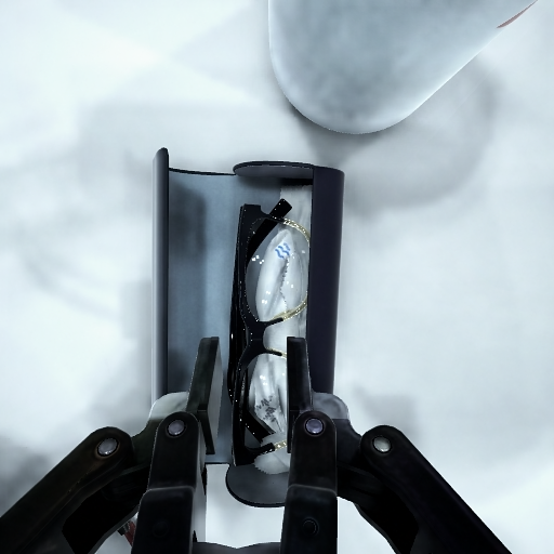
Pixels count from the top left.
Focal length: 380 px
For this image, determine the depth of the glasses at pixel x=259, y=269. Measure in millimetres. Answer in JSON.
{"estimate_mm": 187}
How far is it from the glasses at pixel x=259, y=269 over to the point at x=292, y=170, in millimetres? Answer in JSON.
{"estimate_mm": 50}
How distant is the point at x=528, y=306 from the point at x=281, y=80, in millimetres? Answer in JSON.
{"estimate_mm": 180}
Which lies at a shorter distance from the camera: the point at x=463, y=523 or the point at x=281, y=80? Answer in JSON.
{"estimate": "point at x=463, y=523"}
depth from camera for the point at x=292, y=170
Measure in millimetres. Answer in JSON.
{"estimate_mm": 181}
